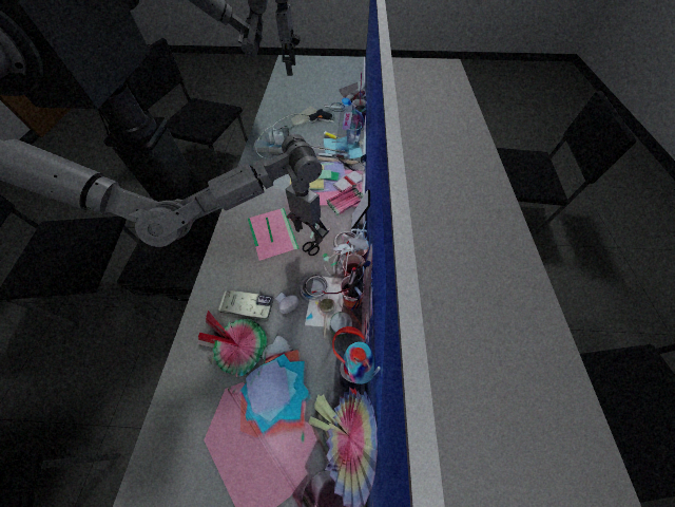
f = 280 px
Prompt: Depth reading at the phone at column 249, row 308?
Response: around 0.879 m

Prompt: What's the range from the camera to the pink paper sheet at column 282, row 226?
Response: around 1.067 m

Prompt: Of the torn white paper at column 282, row 343 and the pastel paper fan at column 360, row 449, which sits deeper in the scene?
Response: the torn white paper

Prompt: If you measured straight from the pink paper sheet at column 282, row 226 to the phone at column 249, row 308 with a ruler, what would you get?
Response: around 0.344 m

Prompt: What is the distance between the camera and pixel column 606, row 394?
Response: around 1.006 m

Prompt: how about pixel column 68, row 367, is it farther than 0.9 m from the camera
Response: yes

